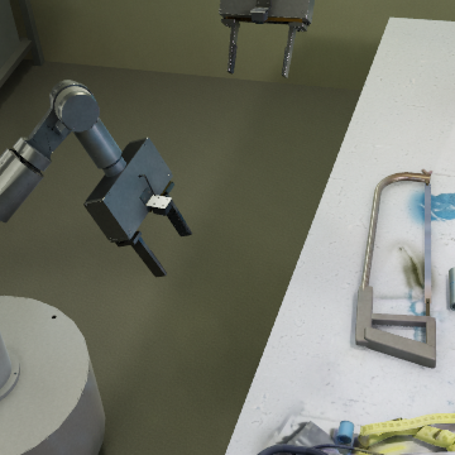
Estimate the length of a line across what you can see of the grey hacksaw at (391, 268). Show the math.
True size ≈ 11.2 cm
Opposite edges: (363, 268), (430, 268)
Size in the image = 430 − 363 = 67 px
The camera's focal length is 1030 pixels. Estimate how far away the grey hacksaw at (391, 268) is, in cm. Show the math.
Depth = focal length × true size ÷ size in the image = 1030 × 11.2 ÷ 67 = 172.2 cm
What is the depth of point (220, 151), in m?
3.264
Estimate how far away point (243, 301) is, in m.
2.766
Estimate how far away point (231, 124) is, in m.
3.359
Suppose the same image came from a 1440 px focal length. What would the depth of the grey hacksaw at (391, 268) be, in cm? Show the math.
Depth = focal length × true size ÷ size in the image = 1440 × 11.2 ÷ 67 = 240.7 cm
